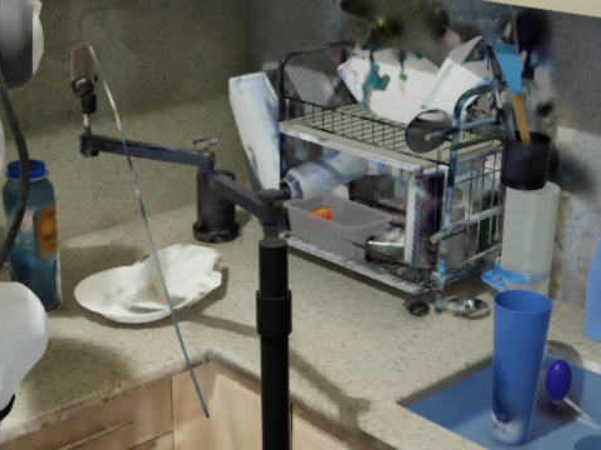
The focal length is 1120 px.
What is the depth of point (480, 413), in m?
1.955
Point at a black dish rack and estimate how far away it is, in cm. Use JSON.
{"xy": [365, 129], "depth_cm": 216.8}
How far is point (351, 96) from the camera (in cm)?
236.9
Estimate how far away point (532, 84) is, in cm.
204.0
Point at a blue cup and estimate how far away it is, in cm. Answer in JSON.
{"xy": [514, 309], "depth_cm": 185.8}
